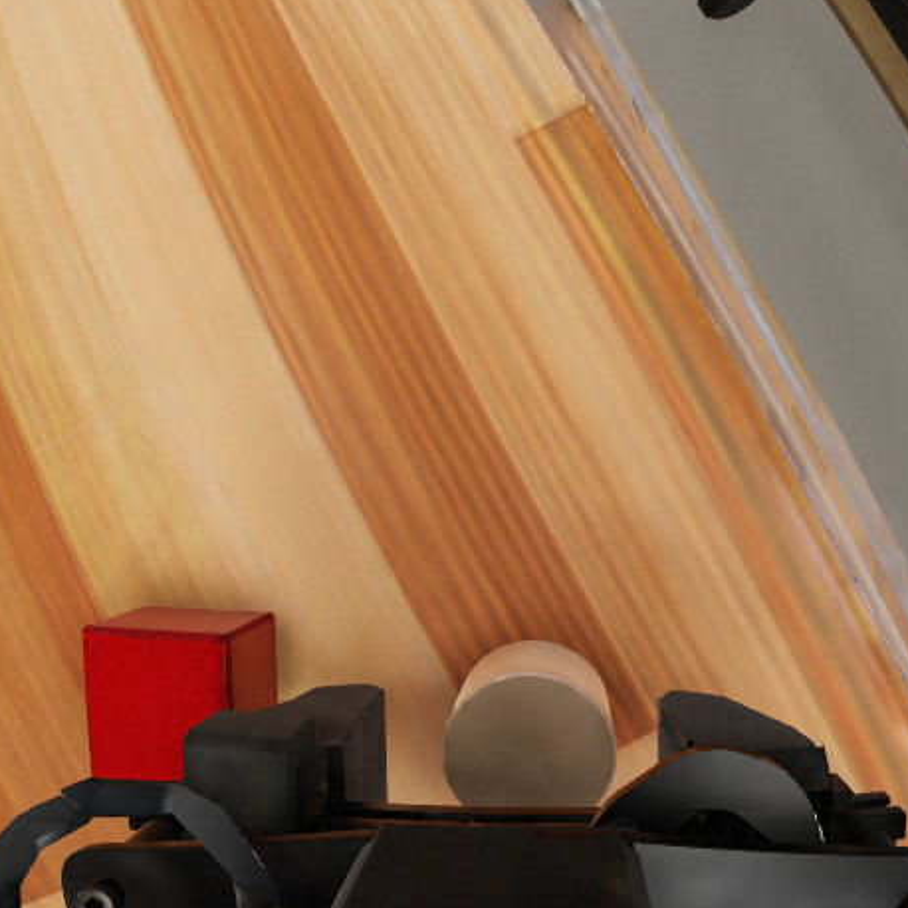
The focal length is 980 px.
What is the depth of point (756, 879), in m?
0.092
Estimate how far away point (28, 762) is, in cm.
18.3
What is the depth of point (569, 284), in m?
0.191
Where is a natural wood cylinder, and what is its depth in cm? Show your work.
Position in the image: (542, 736)
Opposite edges: (446, 723), (612, 723)
Apparent size = 612 - 446 = 166 px
Actual size ≈ 2.7 cm
Depth = focal length * actual size / apparent size = 980 * 2.7 / 166 = 15.9 cm
